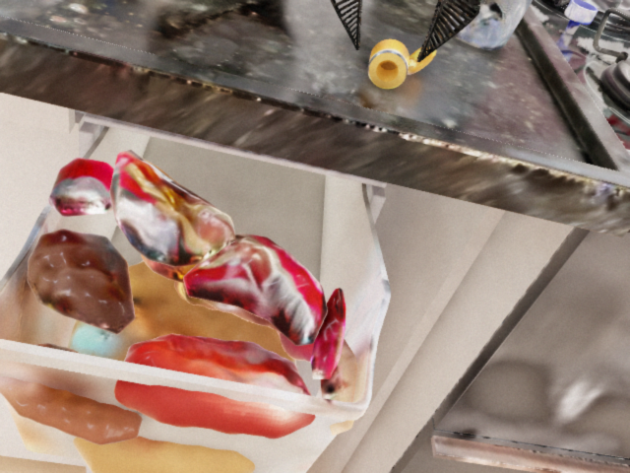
- Tell me whether the spot at [49, 109] is closer to the camera than the shiny wrapper @ [195, 236].
- no
- From where this photo was taken, how far away is the red wrapper @ [227, 421] in meters? Round it.
- 0.33 m
- For the log: distance between the shiny wrapper @ [195, 236] and the red wrapper @ [227, 421] in meters? Round it.
- 0.11 m
- distance from camera to the spot at [157, 146] in meters? Round it.
- 0.71 m
- What's nearer the camera in this picture, the spot at [477, 27] or the spot at [350, 156]?
- the spot at [350, 156]
- Is the spot at [309, 88] at less than 0.18 m from the camera?
- no
- From where this photo was taken, how far away is the spot at [542, 412] in meters? Round it.
- 0.65 m
